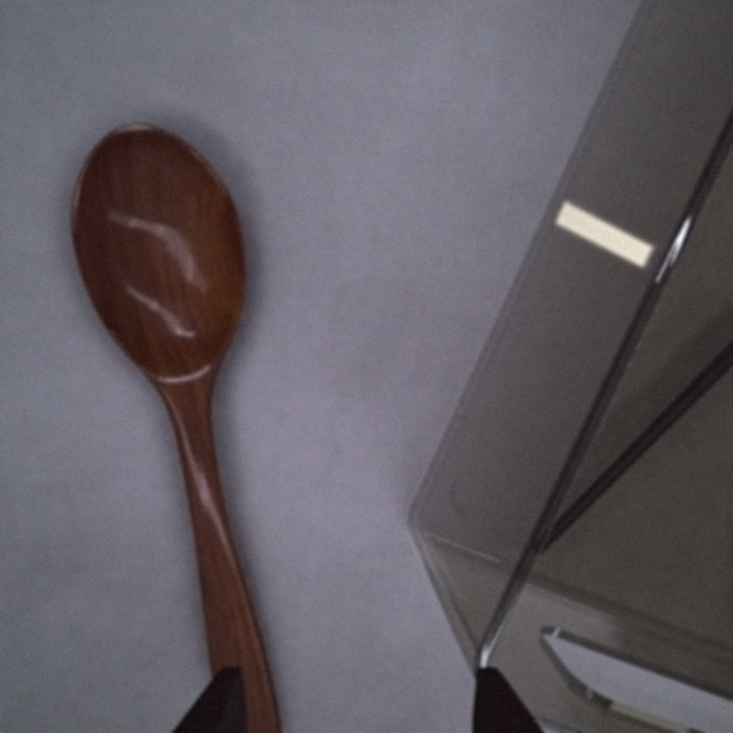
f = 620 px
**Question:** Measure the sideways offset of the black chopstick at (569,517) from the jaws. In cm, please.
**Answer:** Something like 6.0 cm right.

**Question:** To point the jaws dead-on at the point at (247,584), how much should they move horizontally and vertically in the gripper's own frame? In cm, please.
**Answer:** The sideways and vertical offset from the gripper's axis to the point at (247,584) is 3.4 cm left and 4.5 cm down.

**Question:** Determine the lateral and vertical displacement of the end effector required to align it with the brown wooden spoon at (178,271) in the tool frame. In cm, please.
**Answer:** It's 5.0 cm left and 4.2 cm up in the gripper's frame.

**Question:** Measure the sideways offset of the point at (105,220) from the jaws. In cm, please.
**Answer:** Something like 6.6 cm left.

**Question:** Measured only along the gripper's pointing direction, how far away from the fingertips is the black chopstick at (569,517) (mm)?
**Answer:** 79 mm in the pointing direction.

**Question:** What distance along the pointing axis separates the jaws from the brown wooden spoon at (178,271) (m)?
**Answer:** 0.097 m or so.

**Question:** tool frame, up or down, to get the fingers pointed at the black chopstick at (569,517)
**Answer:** For pointing at the black chopstick at (569,517), the required vertical shift in the gripper frame is down.

